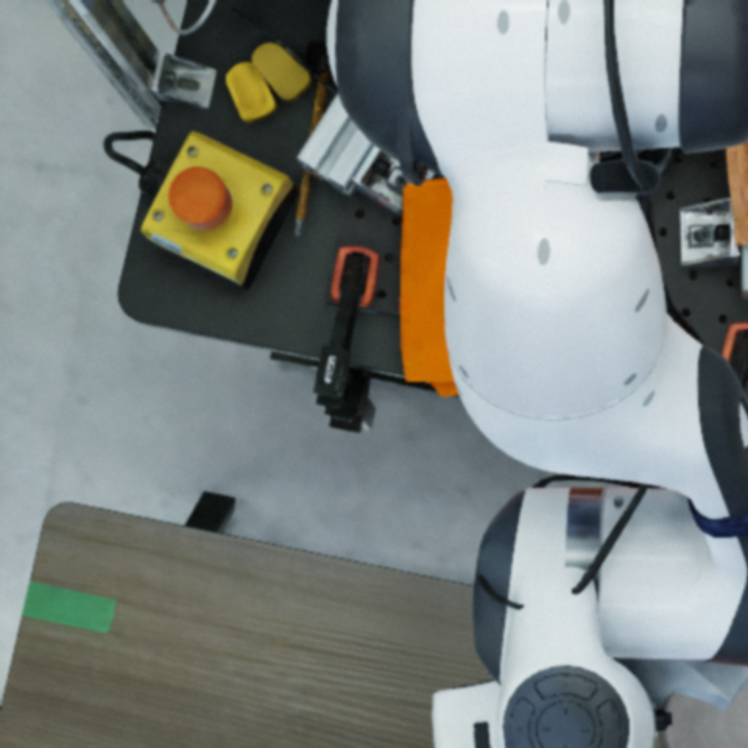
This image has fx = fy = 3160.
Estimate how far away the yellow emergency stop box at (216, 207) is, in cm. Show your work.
True size ≈ 9.9 cm
Edges: (143, 171), (275, 237)
Size in the image = √((275 − 143)² + (237 − 171)²) = 148 px
Depth = focal length × true size / size in the image = 3160 × 9.9 / 148 = 211.4 cm
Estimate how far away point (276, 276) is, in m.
2.14
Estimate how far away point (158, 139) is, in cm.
215.4
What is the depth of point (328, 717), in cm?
210.1
